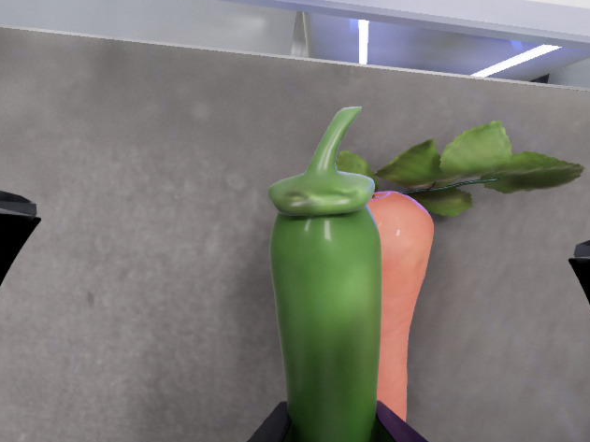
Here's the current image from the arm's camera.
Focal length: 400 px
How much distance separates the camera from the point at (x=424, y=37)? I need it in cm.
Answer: 54.1cm from the camera.
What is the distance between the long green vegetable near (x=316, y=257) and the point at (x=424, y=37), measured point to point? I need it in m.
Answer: About 0.550m apart.
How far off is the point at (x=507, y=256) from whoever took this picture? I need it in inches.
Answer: Depth: 7.3in.
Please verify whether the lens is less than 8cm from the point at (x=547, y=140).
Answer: no
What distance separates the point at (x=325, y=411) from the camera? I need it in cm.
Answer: Estimated at 10.2cm.
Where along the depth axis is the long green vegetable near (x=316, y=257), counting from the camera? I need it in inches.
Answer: 3.5in, roughly.
